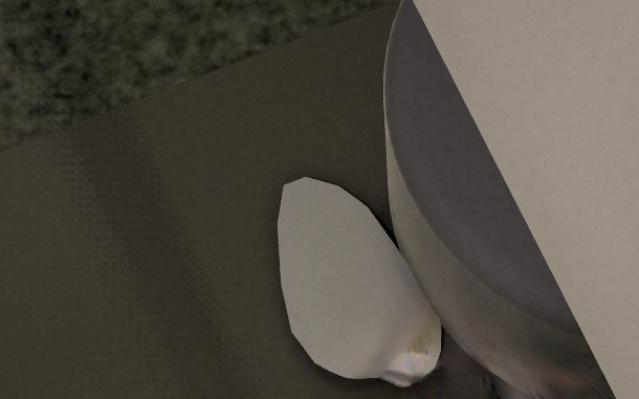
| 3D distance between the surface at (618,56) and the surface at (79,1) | 0.795 metres. |
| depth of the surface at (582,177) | 0.702 metres. |
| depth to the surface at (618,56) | 0.629 metres. |
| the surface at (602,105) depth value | 0.658 metres. |
